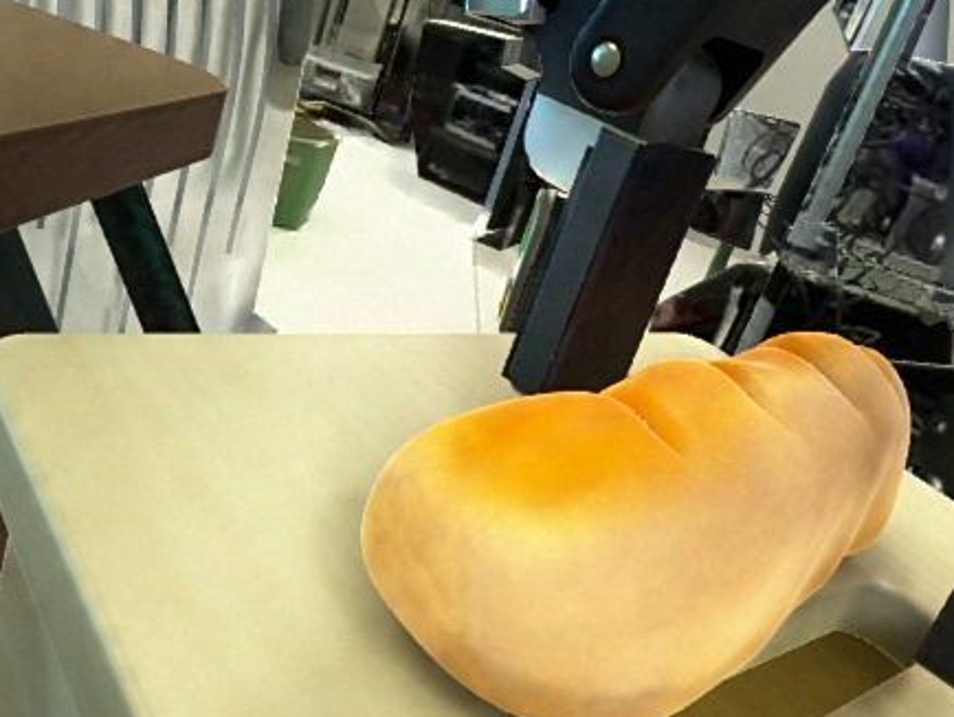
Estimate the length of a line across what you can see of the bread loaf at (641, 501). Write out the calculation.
Physical size ≈ 3.2 cm
Edges: (612, 387), (692, 701)
Size in the image = √((692 - 612)² + (701 - 387)²) = 324 px
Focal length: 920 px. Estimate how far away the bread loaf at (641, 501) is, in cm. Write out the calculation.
Depth = focal length × physical size / size in the image = 920 × 3.2 / 324 = 9.1 cm
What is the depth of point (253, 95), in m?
0.53
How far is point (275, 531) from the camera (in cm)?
9.4
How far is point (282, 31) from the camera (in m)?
0.50
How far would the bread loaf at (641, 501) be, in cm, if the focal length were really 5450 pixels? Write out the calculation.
Depth = focal length × physical size / size in the image = 5450 × 3.2 / 324 = 53.8 cm
